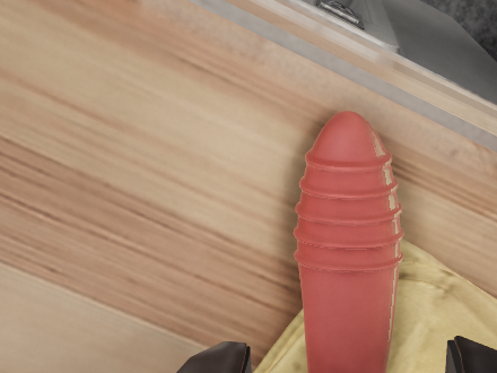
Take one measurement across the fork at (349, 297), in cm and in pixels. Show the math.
Real size ≈ 2.1 cm
Edge pixels: (301, 297), (396, 297)
Apparent size = 396 - 301 = 95 px
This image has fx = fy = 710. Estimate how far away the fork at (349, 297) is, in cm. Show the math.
Depth = focal length · real size / apparent size = 710 · 2.1 / 95 = 15.7 cm
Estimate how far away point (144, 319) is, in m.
0.175
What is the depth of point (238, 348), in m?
0.142
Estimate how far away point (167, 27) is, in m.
0.146
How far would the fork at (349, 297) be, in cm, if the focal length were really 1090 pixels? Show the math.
Depth = focal length · real size / apparent size = 1090 · 2.1 / 95 = 24.1 cm
